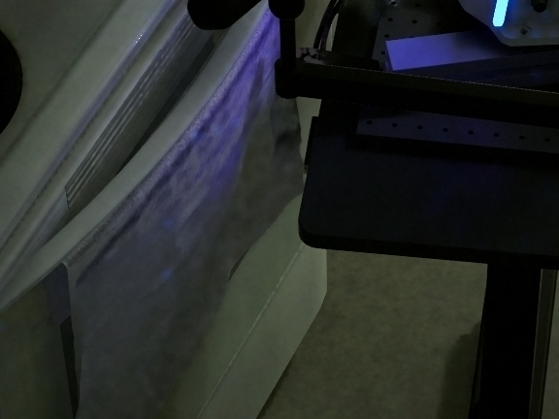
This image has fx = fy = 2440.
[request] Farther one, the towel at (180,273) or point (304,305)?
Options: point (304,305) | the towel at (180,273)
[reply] point (304,305)
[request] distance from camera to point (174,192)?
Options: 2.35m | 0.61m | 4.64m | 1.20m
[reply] 2.35m
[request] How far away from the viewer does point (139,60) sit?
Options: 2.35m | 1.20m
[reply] 2.35m
